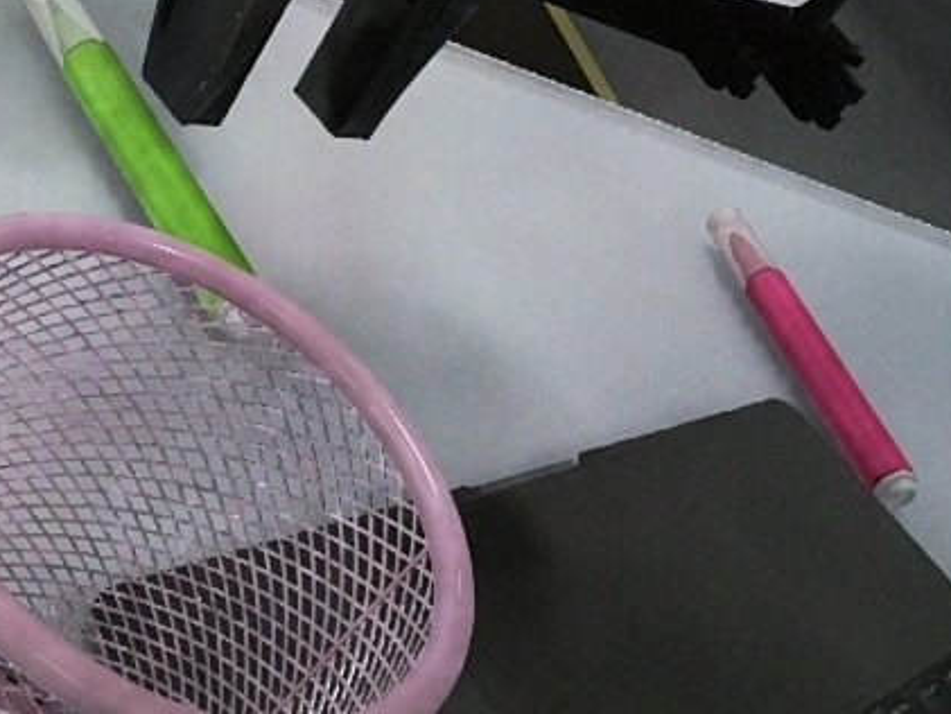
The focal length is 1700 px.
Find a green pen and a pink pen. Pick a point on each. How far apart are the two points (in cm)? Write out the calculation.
Green pen: at (125, 132), depth ≈ 43.5 cm
Pink pen: at (877, 453), depth ≈ 53.5 cm
Difference in the image plane ≈ 24.6 cm
Depth difference = 53.5 - 43.5 = 10.0 cm
Straight-line distance = √(difference in the image plane² + depth difference²) = √(24.6² + 10.0²) = 26.6 cm
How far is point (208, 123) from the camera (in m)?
0.39
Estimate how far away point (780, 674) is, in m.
0.41
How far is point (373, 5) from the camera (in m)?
0.41
